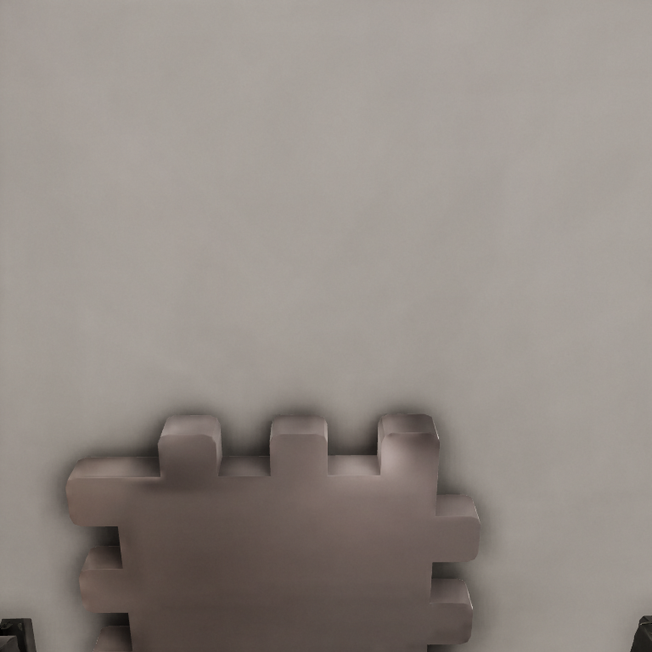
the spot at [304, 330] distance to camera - 4 in
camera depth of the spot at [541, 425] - 4 in
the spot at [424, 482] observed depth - 4 in
